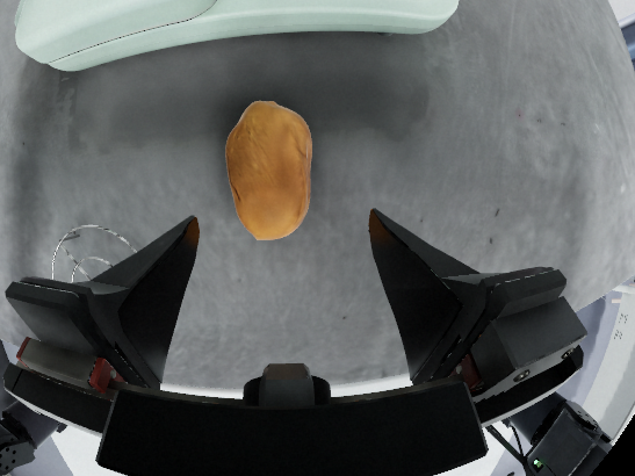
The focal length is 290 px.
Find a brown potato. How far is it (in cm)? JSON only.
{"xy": [262, 188], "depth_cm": 17.2}
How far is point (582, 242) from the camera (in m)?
0.214
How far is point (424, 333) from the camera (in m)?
0.078
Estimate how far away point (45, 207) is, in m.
0.222
